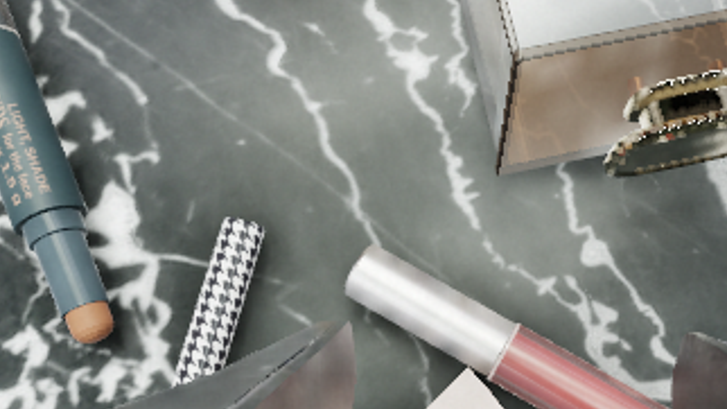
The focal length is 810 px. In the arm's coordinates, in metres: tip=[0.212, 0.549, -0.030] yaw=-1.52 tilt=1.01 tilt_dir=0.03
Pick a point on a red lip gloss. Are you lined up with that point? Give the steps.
Red lip gloss: pixel (576, 394)
Going straight down, the gripper lands at: (493, 351)
Gap right in the image: about 0.020 m
Gap up in the image: about -0.010 m
Image right, in the arm's axes = (cos(yaw), sin(yaw)) = (cos(-1.52), sin(-1.52)) = (0.051, -0.999)
Image up, in the arm's axes = (-sin(yaw), cos(yaw)) = (0.999, 0.051)
Move = gap right * image right + gap up * image up = 0.020 * (0.051, -0.999) + (-0.010) * (0.999, 0.051) = (-0.009, -0.020) m
Goal = tip + move = (0.212, 0.549) + (-0.009, -0.020) = (0.203, 0.529) m
Length of the move = sqrt((-0.009)^2 + (-0.020)^2) = 0.022 m
Lined up (within 0.02 m)? 0.022 >= 0.02, so no
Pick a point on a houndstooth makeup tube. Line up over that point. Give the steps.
Houndstooth makeup tube: pixel (226, 292)
Going straight down, the gripper lands at: (493, 351)
Gap right in the image: about -0.062 m
Gap up in the image: about 0.014 m
Image right, in the arm's axes = (cos(yaw), sin(yaw)) = (cos(-1.52), sin(-1.52)) = (0.051, -0.999)
Image up, in the arm's axes = (-sin(yaw), cos(yaw)) = (0.999, 0.051)
Move = gap right * image right + gap up * image up = -0.062 * (0.051, -0.999) + 0.014 * (0.999, 0.051) = (0.011, 0.063) m
Goal = tip + move = (0.212, 0.549) + (0.011, 0.063) = (0.223, 0.612) m
Length of the move = sqrt(0.011^2 + 0.063^2) = 0.064 m
Lined up to begin with (within 0.02 m)? 0.064 >= 0.02, so no
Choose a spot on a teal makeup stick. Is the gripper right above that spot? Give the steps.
Teal makeup stick: pixel (14, 105)
Going straight down, the gripper lands at: (493, 351)
Gap right in the image: about -0.114 m
Gap up in the image: about 0.058 m
Image right, in the arm's axes = (cos(yaw), sin(yaw)) = (cos(-1.52), sin(-1.52)) = (0.051, -0.999)
Image up, in the arm's axes = (-sin(yaw), cos(yaw)) = (0.999, 0.051)
Move = gap right * image right + gap up * image up = -0.114 * (0.051, -0.999) + 0.058 * (0.999, 0.051) = (0.052, 0.117) m
Goal = tip + move = (0.212, 0.549) + (0.052, 0.117) = (0.264, 0.666) m
Length of the move = sqrt(0.052^2 + 0.117^2) = 0.128 m
Lined up (within 0.02 m)? 0.128 >= 0.02, so no
